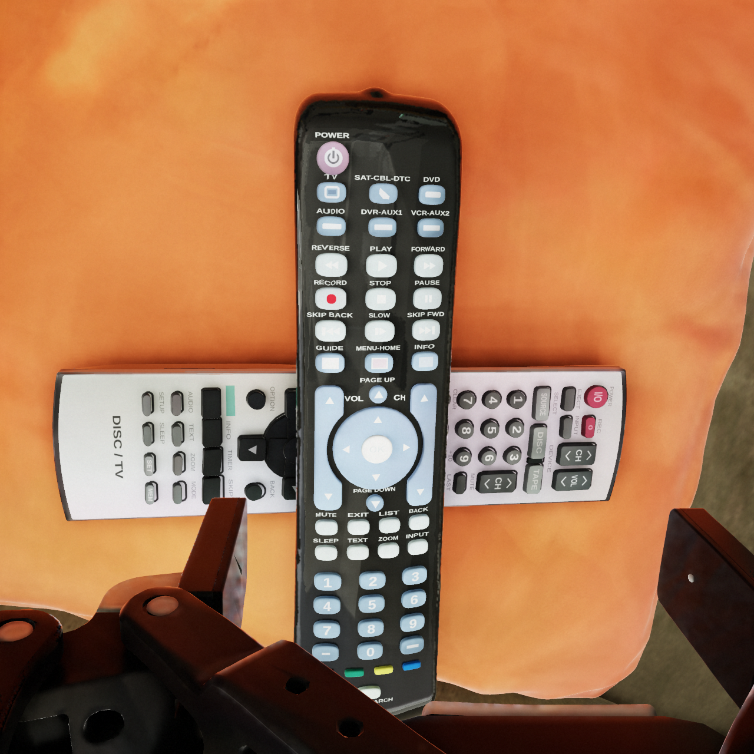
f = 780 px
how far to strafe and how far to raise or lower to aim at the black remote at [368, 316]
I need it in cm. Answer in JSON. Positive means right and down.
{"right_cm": -1.4, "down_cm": -3.2}
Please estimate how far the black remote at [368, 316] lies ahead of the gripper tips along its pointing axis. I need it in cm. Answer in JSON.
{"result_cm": 6.5}
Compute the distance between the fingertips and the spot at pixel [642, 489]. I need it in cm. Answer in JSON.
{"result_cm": 16.2}
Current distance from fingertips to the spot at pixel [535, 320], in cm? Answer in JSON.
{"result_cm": 12.6}
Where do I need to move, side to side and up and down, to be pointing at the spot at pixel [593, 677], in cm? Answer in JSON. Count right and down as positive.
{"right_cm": 9.1, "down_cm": 15.1}
